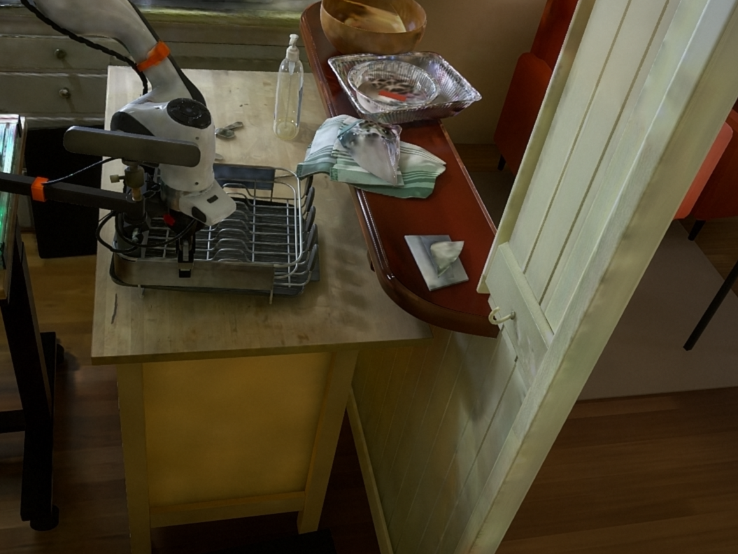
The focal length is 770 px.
Need depth of the flat grey rectangle located at [435, 272] from the camera.
A: 0.73 metres
B: 1.46 metres
=> B
Is distance camera to the grey plate rack located at [259, 251] smaller than 0.7 metres?
A: Yes
B: No
=> B
If you stretched a string from the grey plate rack located at [259, 251] straight to the large wooden bowl located at [397, 27], how long would it be?
A: 1.28 metres
B: 1.92 metres
C: 0.86 metres
=> C
